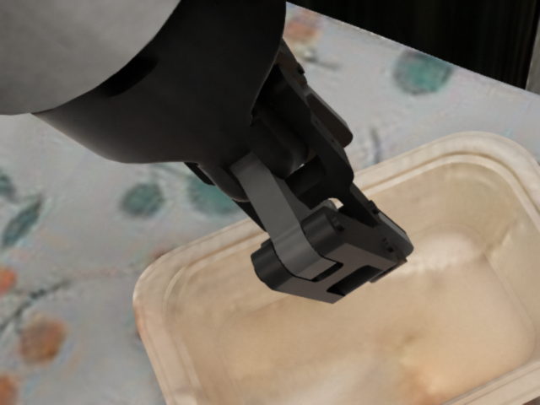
### Any idea how far the point at 347,196 is from the point at 414,267, in mm?
171

### What's the range from the camera to the point at 300,116, in mm?
309

### Give me the range from the camera to the point at 347,196. (in mm)
330

### So how far away from us is the point at 375,351 in this picture, in mm?
470

### Compare the point at 270,270 with the point at 497,305: which one is closer to the camera?
point at 270,270

### how far away is the point at 421,180 from the camera in this shot
(in mm)
481

### Depth estimate for the point at 414,267, please. (in mm)
491

